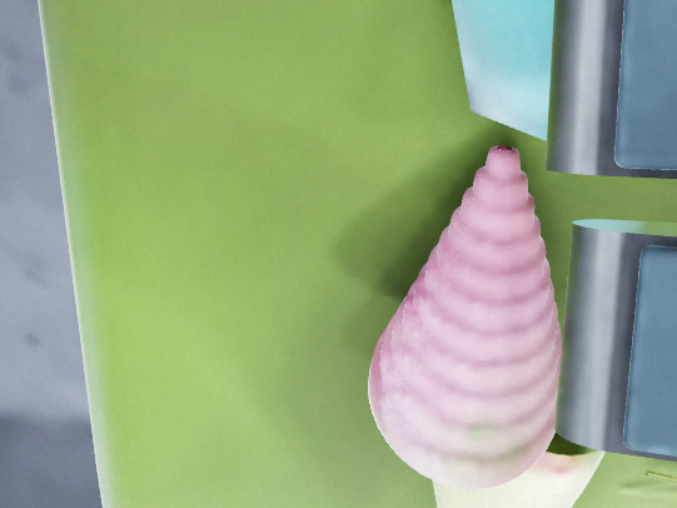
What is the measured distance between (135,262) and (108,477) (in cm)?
8.9

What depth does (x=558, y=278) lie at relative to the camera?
0.25 m

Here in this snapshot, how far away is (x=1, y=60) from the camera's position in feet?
3.80

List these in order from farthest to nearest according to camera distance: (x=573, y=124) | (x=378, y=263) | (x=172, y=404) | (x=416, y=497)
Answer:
(x=416, y=497) → (x=172, y=404) → (x=378, y=263) → (x=573, y=124)

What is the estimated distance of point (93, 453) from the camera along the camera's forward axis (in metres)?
1.66

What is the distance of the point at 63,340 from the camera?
147.5 cm

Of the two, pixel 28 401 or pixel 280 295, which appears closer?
pixel 280 295

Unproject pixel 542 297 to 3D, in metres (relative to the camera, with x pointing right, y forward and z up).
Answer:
(0.041, 0.225, -0.009)

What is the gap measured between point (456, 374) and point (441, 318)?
1.2 cm

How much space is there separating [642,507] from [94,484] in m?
1.51

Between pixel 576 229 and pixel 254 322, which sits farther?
pixel 254 322

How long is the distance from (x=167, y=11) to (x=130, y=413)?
0.12 metres

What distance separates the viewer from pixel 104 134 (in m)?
0.22

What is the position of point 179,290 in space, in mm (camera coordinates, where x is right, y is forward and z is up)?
(-36, 251, -8)

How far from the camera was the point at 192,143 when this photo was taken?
0.723 ft

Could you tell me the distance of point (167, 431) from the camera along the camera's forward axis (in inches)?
11.36

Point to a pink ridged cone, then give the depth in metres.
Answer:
(494,340), 0.220 metres

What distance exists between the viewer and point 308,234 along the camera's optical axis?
0.24 meters
